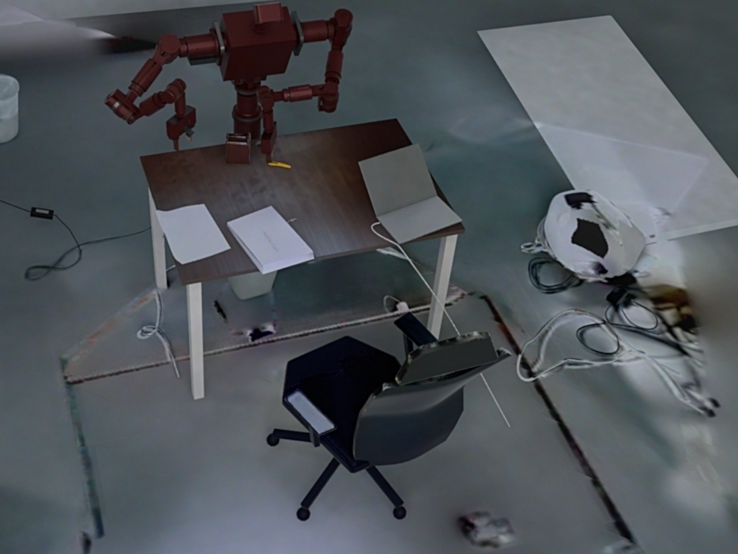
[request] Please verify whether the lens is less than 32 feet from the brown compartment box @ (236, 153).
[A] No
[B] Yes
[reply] [B] Yes
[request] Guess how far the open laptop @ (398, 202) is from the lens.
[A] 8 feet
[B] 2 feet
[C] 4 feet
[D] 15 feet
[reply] [D] 15 feet
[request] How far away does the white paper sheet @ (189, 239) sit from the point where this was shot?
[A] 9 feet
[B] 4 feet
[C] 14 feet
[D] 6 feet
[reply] [C] 14 feet
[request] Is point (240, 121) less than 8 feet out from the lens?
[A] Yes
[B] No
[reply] [B] No
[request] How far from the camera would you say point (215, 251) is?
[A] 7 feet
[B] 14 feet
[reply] [B] 14 feet
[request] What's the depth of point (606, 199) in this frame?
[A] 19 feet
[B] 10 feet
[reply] [A] 19 feet
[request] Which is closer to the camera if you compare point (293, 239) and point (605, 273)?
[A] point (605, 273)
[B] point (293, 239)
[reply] [B] point (293, 239)
